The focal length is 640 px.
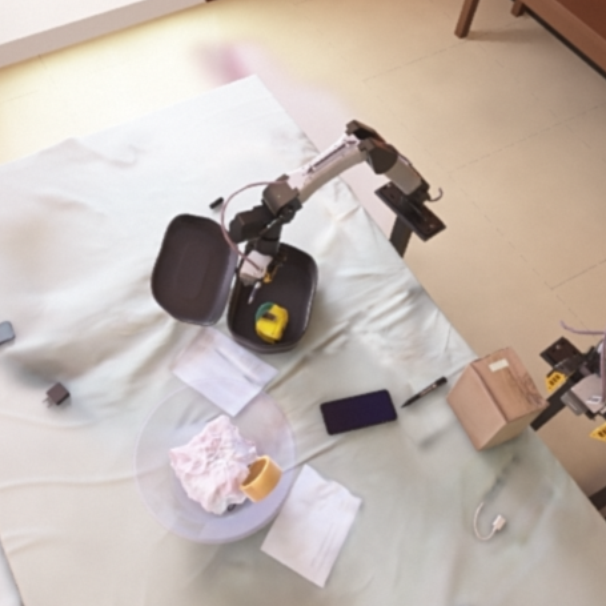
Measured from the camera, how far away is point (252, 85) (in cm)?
204.1

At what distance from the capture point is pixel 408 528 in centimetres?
140.4

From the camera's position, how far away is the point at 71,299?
63.45 inches

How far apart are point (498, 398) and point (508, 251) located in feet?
3.825

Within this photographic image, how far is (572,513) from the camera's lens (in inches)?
57.04

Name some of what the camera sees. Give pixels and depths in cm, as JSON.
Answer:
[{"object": "white paper slip", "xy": [303, 530], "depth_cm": 138.3}, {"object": "brown cardboard box", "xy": [486, 392], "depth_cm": 135.2}, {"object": "crumpled plastic bag", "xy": [215, 477], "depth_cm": 133.4}, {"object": "black phone", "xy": [366, 417], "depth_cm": 150.9}, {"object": "yellow-orange tape roll", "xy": [256, 490], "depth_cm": 131.2}]

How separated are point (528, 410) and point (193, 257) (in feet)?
2.719

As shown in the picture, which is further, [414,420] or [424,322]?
[424,322]

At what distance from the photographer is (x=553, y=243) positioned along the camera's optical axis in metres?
2.421

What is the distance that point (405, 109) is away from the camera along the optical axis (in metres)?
2.718

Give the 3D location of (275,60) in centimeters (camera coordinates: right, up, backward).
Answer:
(-12.6, 108.6, -282.4)

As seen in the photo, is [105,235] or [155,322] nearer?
[155,322]

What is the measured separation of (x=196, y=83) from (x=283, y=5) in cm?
66.5

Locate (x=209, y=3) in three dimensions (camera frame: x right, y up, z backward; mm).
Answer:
(-448, 1441, -2998)

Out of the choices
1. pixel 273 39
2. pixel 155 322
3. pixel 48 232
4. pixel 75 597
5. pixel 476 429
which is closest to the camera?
pixel 75 597

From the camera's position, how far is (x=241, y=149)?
1.902m

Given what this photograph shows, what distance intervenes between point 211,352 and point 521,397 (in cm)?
70.8

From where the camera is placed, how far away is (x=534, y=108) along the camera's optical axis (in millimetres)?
2768
